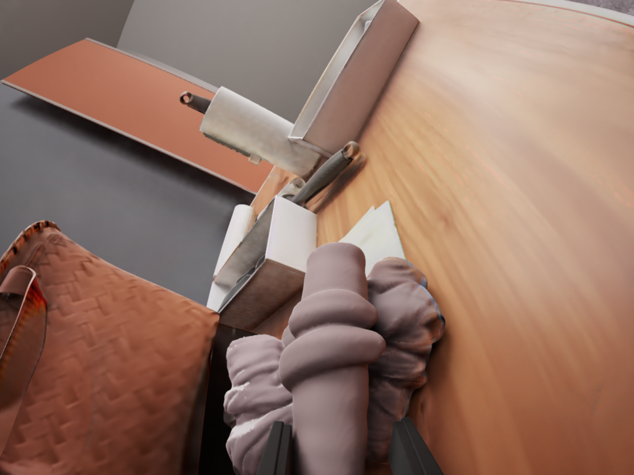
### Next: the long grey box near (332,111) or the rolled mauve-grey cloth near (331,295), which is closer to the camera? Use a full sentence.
Between the long grey box near (332,111) and the rolled mauve-grey cloth near (331,295), the one closer to the camera is the rolled mauve-grey cloth.

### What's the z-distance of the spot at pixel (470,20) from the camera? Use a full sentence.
The distance between the lens and the spot at pixel (470,20) is 22.2 cm.

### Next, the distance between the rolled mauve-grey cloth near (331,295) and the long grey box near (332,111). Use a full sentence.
In the real scene, the rolled mauve-grey cloth near (331,295) and the long grey box near (332,111) are separated by 26.3 cm, point to point.

